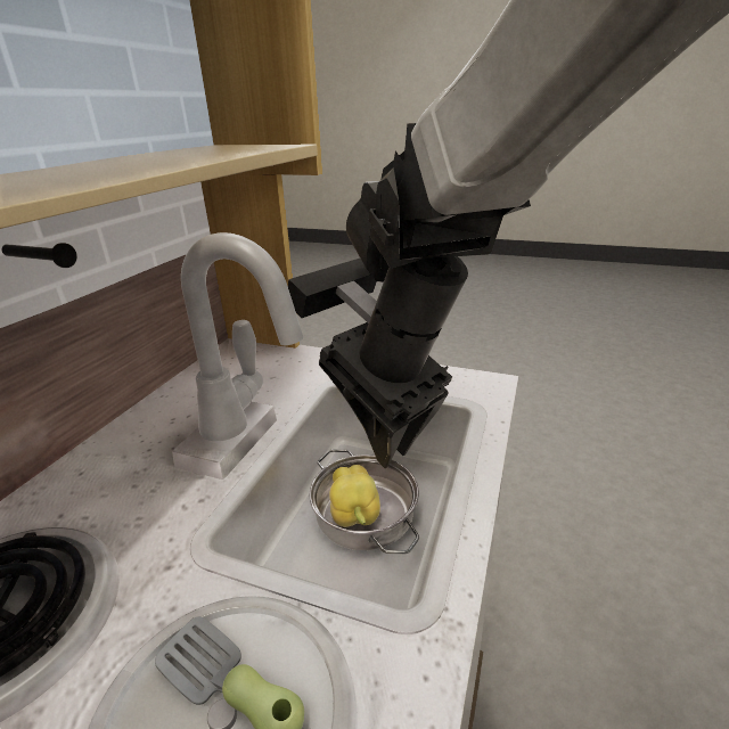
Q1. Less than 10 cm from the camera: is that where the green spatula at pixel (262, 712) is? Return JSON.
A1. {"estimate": false}

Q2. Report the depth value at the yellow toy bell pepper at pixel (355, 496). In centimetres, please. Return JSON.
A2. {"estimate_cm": 41.5}

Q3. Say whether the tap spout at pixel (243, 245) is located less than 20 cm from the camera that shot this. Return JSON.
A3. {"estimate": false}

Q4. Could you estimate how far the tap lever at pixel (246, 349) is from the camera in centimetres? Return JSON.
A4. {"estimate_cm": 44.4}

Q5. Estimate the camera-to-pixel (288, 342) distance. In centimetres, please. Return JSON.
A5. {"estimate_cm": 35.5}

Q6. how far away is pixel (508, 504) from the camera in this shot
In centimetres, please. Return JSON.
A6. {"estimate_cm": 119.0}

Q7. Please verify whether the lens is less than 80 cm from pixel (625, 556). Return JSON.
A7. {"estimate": false}

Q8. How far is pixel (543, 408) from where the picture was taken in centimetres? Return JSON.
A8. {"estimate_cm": 155.6}

